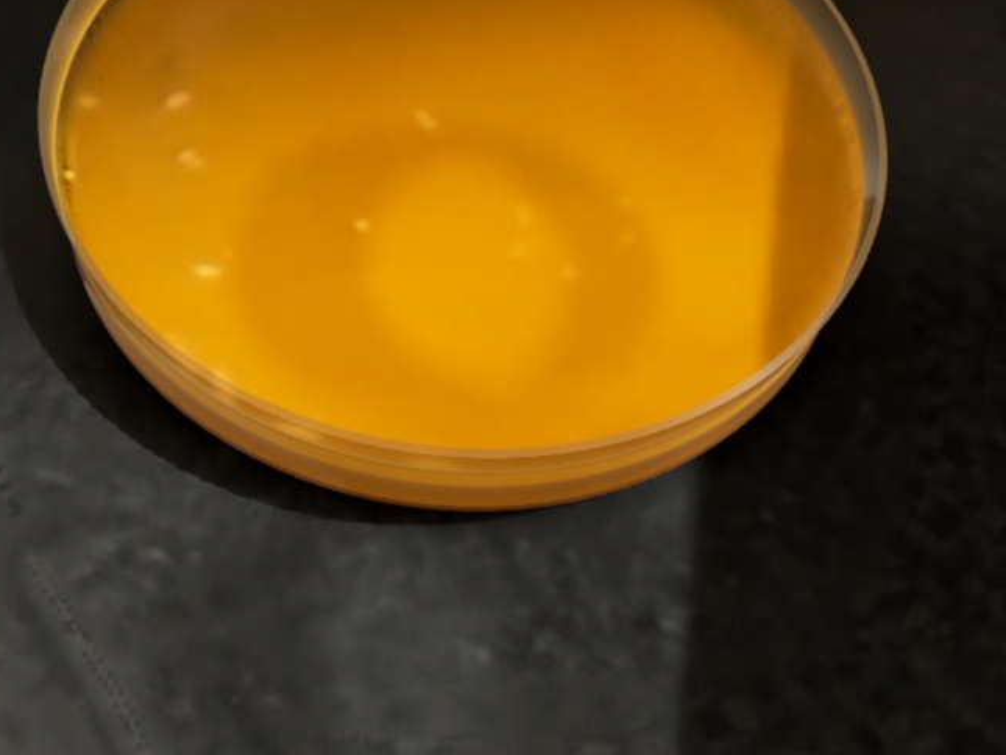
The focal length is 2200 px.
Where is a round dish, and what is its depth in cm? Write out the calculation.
Position in the image: (626, 77)
Opposite edges: (48, 184), (885, 184)
Size in pixels = 885 - 48 = 837 px
True size ≈ 11.2 cm
Distance = focal length × true size / size in pixels = 2200 × 11.2 / 837 = 29.4 cm
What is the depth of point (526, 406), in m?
0.274
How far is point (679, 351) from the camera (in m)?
0.280
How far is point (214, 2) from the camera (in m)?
0.313
